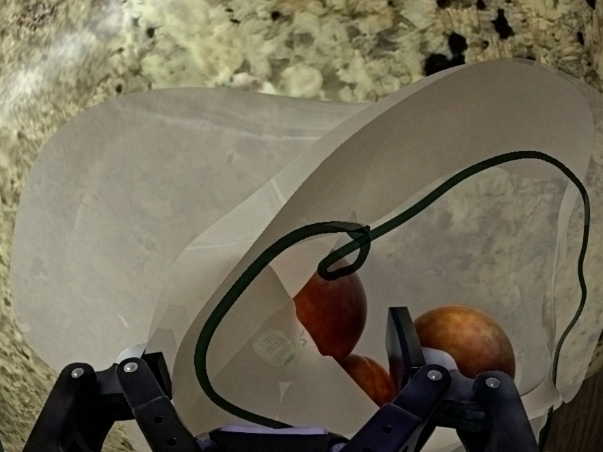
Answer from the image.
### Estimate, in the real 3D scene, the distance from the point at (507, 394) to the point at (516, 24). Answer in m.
0.166 meters

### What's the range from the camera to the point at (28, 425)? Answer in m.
0.269 meters

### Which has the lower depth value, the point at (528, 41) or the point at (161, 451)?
the point at (161, 451)

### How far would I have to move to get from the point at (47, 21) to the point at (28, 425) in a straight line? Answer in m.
0.367 meters

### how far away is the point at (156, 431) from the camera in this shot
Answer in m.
0.082 meters

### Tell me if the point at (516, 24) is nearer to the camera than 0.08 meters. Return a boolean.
false

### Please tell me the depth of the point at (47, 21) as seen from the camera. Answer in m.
0.146 meters

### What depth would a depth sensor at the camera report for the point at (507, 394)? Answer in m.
0.093 meters

